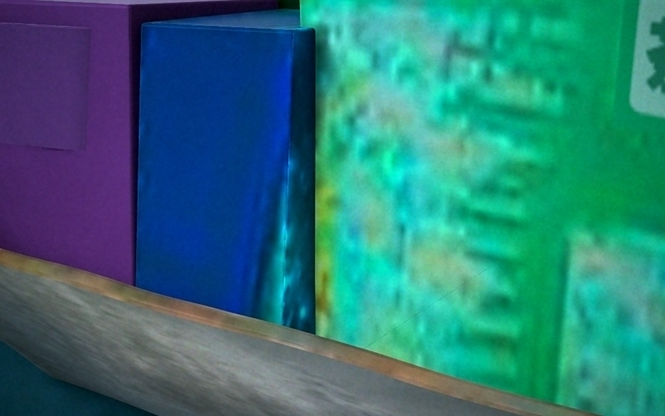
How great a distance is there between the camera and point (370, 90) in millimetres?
401

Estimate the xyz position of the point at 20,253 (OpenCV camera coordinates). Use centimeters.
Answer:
(-7.5, 1.1, 43.9)

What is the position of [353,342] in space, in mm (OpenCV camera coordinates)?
(5, 31, 417)

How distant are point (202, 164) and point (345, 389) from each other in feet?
0.216

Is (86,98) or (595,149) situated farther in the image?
(86,98)

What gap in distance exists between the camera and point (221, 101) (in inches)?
16.09

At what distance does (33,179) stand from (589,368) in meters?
0.142

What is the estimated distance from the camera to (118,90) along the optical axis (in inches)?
16.51

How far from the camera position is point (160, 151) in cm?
41.7

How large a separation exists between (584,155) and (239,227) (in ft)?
0.273

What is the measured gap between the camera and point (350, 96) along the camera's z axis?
405 millimetres

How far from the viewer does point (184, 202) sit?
41.6 cm

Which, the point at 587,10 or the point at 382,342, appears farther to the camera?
the point at 382,342

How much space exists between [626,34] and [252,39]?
8.7 centimetres

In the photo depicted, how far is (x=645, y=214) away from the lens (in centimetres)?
36.7

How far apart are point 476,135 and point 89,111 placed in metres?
0.095

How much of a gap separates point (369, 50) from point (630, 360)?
0.088m

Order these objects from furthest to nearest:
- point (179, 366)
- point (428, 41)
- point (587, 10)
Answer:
point (179, 366), point (428, 41), point (587, 10)

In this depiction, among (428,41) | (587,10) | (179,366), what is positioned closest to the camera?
(587,10)

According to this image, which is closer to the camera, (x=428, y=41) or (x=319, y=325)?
(x=428, y=41)

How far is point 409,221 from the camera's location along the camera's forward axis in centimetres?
40.2

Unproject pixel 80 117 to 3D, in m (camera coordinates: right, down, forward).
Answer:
(-0.059, -0.021, 0.425)

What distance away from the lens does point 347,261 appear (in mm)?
414
